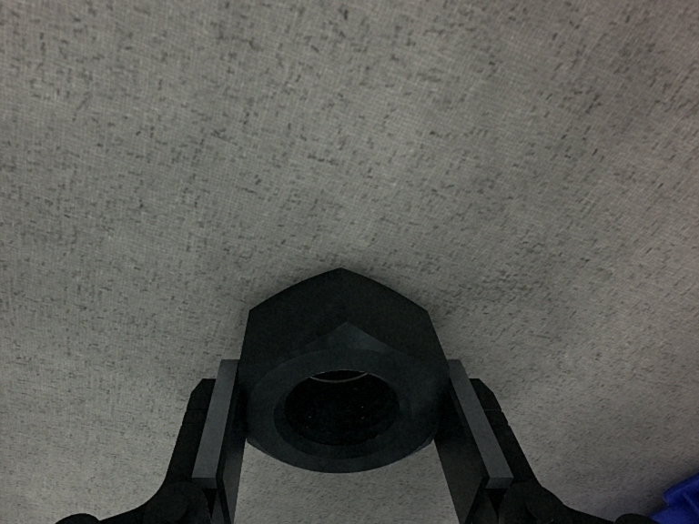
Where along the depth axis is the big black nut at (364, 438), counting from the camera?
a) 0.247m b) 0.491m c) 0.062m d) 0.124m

d

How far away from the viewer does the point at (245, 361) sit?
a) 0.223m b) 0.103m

b

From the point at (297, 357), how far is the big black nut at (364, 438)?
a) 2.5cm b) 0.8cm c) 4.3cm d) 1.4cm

c

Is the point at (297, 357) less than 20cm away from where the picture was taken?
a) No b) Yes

b

